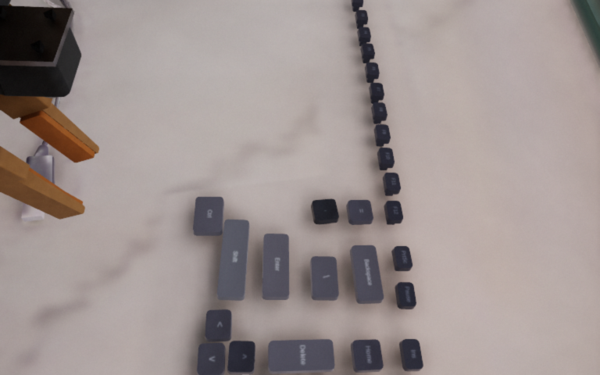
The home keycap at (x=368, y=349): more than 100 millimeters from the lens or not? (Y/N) Y
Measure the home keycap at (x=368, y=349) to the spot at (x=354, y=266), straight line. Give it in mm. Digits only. 47
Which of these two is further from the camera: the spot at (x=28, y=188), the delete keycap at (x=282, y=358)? delete keycap at (x=282, y=358)
